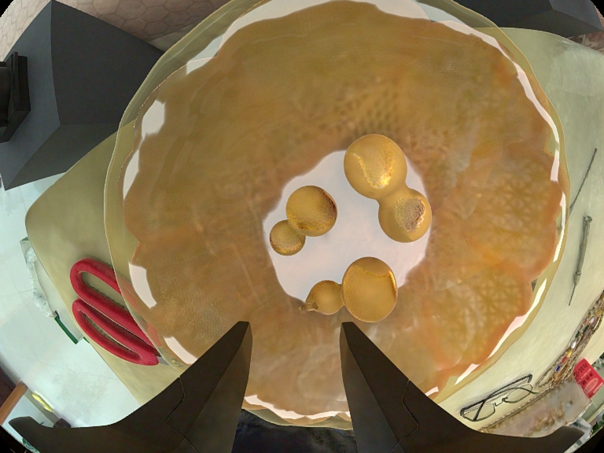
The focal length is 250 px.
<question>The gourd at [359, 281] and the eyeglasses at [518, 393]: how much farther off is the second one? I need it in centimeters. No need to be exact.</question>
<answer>9</answer>
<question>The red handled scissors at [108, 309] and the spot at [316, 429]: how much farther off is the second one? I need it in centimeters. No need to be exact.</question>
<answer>3</answer>
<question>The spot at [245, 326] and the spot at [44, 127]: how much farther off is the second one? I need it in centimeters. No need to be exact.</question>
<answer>4</answer>
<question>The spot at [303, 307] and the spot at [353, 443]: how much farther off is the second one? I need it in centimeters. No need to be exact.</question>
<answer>4</answer>
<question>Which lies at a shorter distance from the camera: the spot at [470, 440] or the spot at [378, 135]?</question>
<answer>spot at [470, 440]</answer>
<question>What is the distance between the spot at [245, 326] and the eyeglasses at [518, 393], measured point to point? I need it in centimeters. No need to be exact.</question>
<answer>41</answer>
